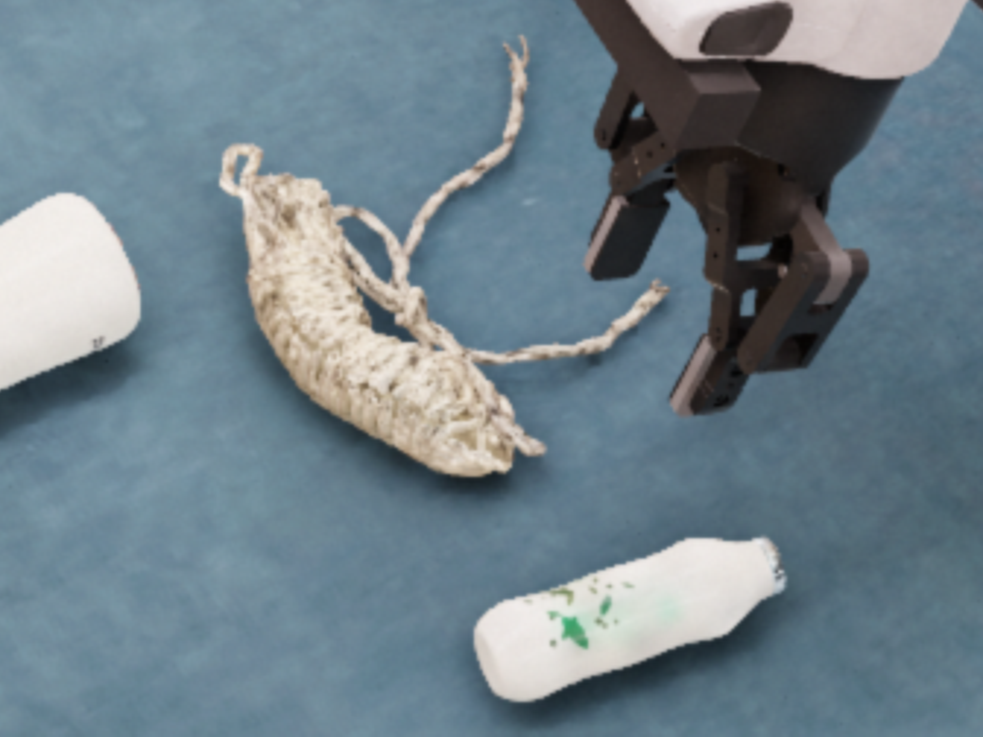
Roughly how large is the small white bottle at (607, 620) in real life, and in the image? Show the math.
Real size ≈ 11.5 cm
Endpoints: (480, 664), (768, 566)
Size in pixels = √((768 − 480)² + (664 − 566)²) = 304 px
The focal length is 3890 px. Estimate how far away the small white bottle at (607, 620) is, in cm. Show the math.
Depth = focal length × real size / size in pixels = 3890 × 11.5 / 304 = 147.2 cm
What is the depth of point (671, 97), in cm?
129.1
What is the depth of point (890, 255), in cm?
161.3
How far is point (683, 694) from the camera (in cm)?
146.7
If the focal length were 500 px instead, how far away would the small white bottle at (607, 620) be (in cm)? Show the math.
Depth = focal length × real size / size in pixels = 500 × 11.5 / 304 = 18.9 cm
